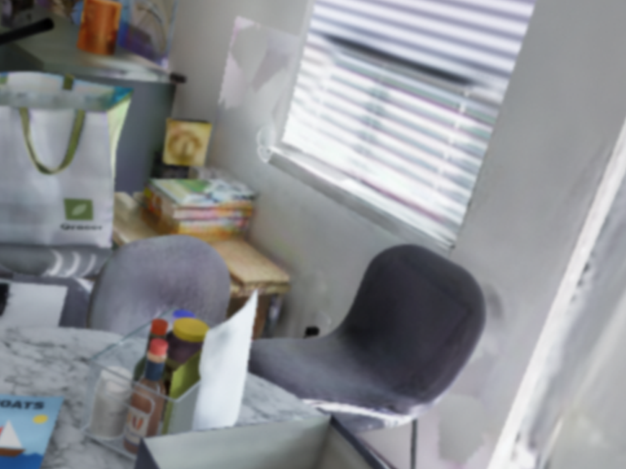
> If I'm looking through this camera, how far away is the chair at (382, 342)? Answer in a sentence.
The scene depth at the chair at (382, 342) is 2.20 m.
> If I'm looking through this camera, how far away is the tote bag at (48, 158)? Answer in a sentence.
The scene depth at the tote bag at (48, 158) is 2.25 m.
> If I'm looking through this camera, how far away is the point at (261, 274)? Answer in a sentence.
The scene depth at the point at (261, 274) is 2.65 m.
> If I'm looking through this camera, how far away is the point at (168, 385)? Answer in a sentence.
The scene depth at the point at (168, 385) is 1.15 m.
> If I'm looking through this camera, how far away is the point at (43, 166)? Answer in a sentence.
The scene depth at the point at (43, 166) is 2.16 m.
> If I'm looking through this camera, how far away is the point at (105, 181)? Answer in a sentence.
The scene depth at the point at (105, 181) is 2.37 m.
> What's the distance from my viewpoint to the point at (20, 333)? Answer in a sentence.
From the lens, the point at (20, 333) is about 1.32 m away.
